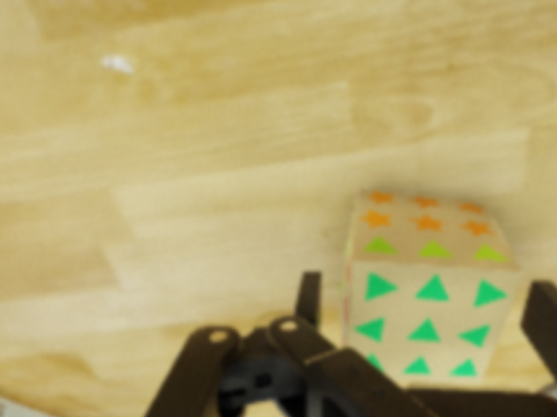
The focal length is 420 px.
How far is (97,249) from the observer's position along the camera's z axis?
21.6 cm

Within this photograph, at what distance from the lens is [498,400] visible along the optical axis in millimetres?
81

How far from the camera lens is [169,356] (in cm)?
24.2

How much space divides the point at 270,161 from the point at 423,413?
0.418 feet

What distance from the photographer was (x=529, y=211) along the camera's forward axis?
171mm

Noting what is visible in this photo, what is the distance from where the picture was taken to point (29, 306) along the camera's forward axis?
0.786 ft

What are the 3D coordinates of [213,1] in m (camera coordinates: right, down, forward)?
(-0.019, -0.065, 0.162)

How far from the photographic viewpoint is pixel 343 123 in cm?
17.0

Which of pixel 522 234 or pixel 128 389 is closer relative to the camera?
pixel 522 234

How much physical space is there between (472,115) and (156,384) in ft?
0.756

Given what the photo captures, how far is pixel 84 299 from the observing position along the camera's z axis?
9.11 inches

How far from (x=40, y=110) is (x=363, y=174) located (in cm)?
13.0

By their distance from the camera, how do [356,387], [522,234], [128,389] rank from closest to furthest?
[356,387]
[522,234]
[128,389]

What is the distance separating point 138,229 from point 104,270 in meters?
0.034

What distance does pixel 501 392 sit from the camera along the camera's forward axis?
0.084 m

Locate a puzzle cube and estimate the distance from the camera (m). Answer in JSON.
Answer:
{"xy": [459, 275], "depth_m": 0.126}

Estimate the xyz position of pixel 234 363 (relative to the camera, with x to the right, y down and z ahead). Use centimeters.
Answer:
(-1.1, 4.3, 10.6)
